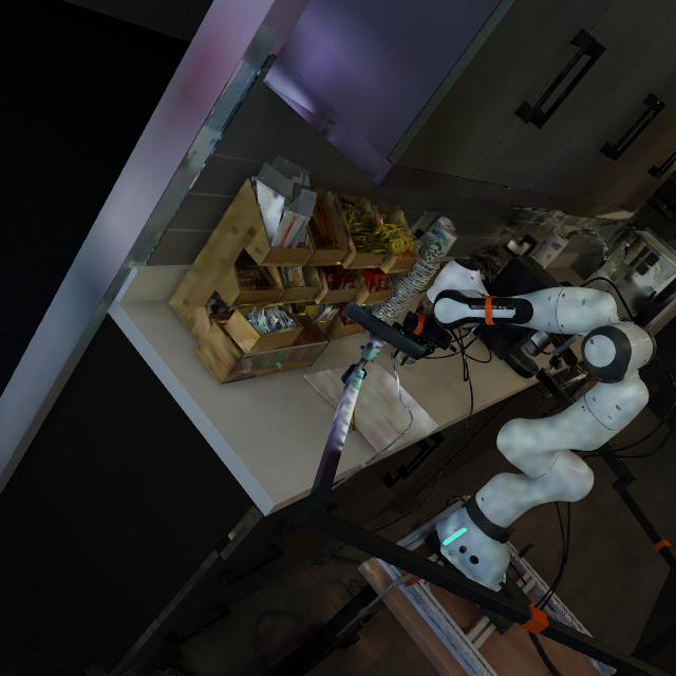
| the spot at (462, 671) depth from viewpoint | 5 ft |
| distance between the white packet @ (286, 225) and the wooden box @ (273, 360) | 1 ft |
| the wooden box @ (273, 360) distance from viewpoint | 6 ft |
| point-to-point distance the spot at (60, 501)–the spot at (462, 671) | 3 ft |
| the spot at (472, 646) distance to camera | 6 ft |
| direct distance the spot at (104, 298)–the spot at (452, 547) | 3 ft |
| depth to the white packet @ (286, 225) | 5 ft |
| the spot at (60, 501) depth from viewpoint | 6 ft |
